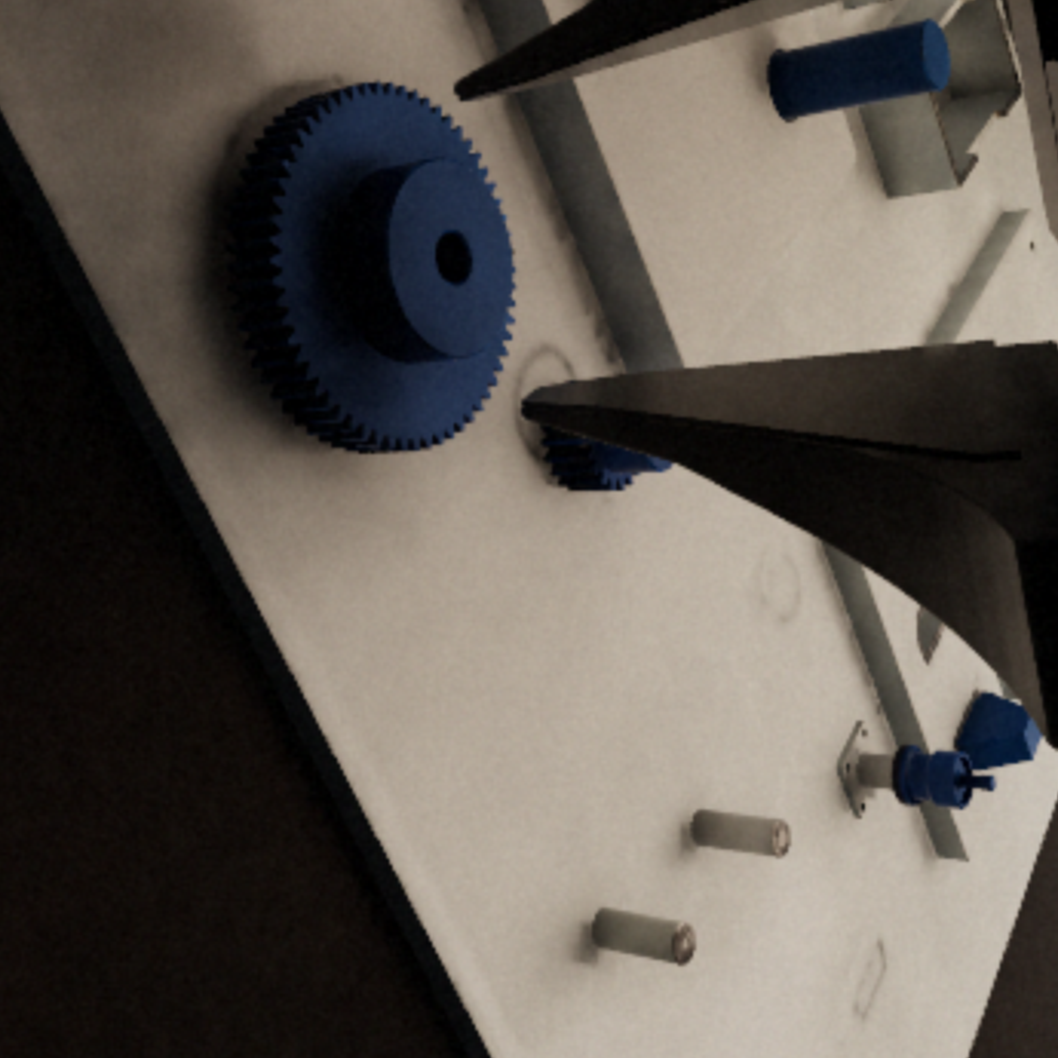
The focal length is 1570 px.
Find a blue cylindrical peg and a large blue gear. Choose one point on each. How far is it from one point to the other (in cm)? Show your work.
Blue cylindrical peg: pixel (903, 47), depth ≈ 34.0 cm
Large blue gear: pixel (391, 203), depth ≈ 24.5 cm
Difference across the image ≈ 11.7 cm
Depth difference = 34.0 − 24.5 = 9.5 cm
Total distance = √(difference across the image² + depth difference²) = √(11.7² + 9.5²) = 15.1 cm
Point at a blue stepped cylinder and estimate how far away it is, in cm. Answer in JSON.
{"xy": [952, 783], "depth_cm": 36.8}
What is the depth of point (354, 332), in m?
0.251
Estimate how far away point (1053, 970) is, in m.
0.491
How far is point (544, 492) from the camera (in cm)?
30.3
